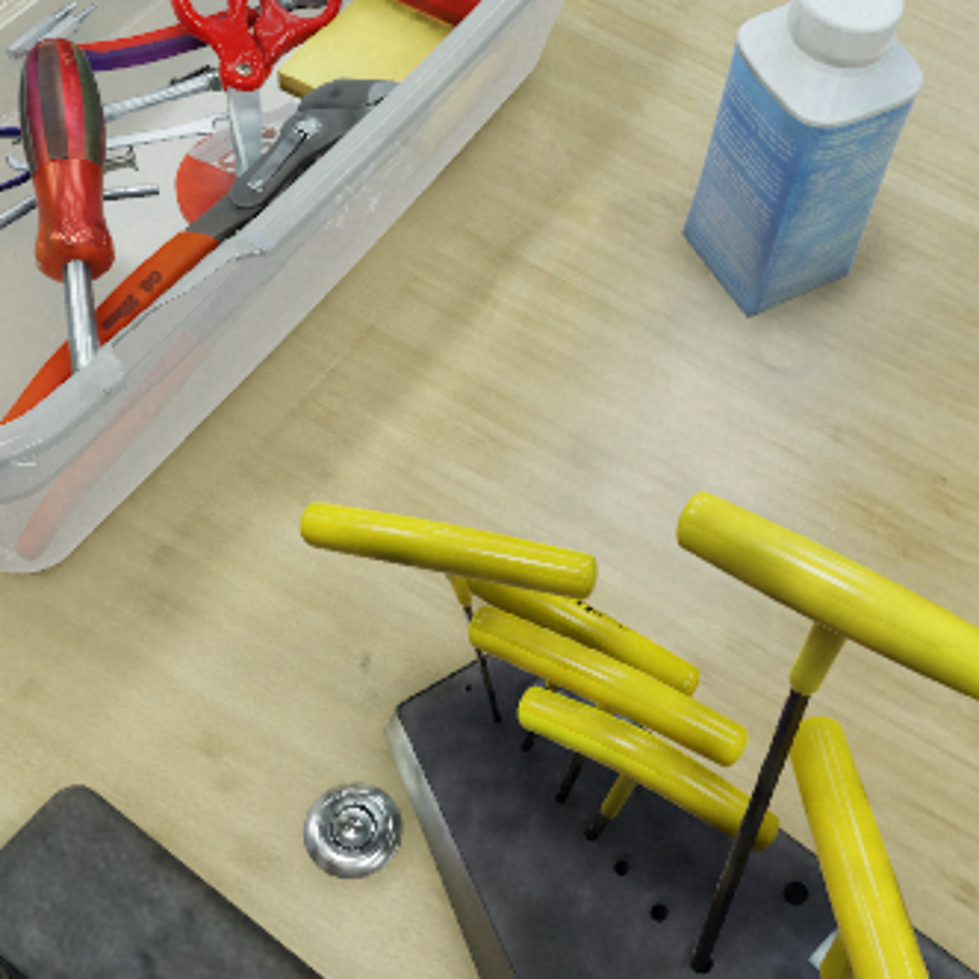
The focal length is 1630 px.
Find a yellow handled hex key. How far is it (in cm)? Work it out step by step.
Position in the image: (467, 552)
Edge pixels: (304, 541), (589, 598)
Size in the image = √((589 − 304)² + (598 − 541)²) = 291 px
Physical size ≈ 7.7 cm
Distance = focal length × physical size / size in the image = 1630 × 7.7 / 291 = 43.1 cm
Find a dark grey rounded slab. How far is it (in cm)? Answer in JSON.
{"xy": [69, 903], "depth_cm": 47.0}
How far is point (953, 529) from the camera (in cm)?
62.5
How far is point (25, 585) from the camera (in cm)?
55.9
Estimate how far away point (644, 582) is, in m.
0.593
